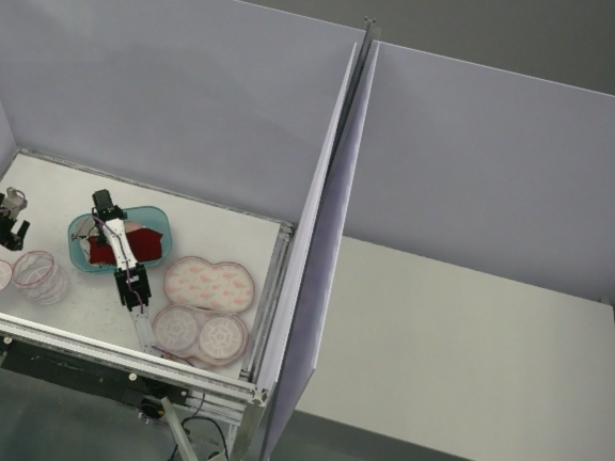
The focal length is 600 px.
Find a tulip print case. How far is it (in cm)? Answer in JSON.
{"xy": [192, 291], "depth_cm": 215.8}
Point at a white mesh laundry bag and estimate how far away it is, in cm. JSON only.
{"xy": [38, 287], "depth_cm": 204.3}
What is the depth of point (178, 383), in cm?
101.2
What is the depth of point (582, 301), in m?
2.254
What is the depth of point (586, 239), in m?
2.058
